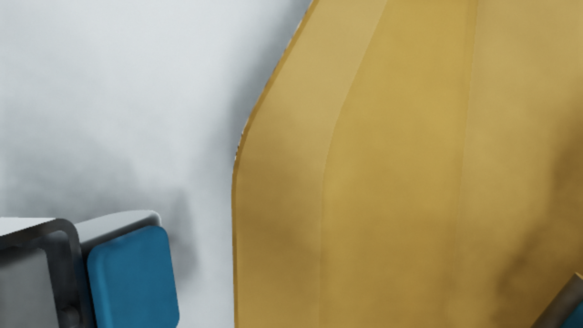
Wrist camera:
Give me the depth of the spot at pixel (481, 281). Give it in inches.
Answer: The spot at pixel (481, 281) appears at a camera distance of 5.5 in.
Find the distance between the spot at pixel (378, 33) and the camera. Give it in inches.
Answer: The camera's distance to the spot at pixel (378, 33) comes out to 3.9 in.
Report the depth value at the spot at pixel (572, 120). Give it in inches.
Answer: The photo places the spot at pixel (572, 120) at a depth of 5.1 in.
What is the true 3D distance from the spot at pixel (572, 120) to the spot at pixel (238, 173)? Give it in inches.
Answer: The straight-line distance between the spot at pixel (572, 120) and the spot at pixel (238, 173) is 3.2 in.
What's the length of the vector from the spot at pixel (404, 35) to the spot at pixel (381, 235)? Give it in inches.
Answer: Straight-line distance, the spot at pixel (404, 35) to the spot at pixel (381, 235): 1.6 in.
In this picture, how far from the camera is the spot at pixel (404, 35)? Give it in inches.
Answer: Along the camera's viewing axis, the spot at pixel (404, 35) is 4.1 in out.
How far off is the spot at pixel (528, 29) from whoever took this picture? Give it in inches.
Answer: The distance from the camera to the spot at pixel (528, 29) is 4.9 in.
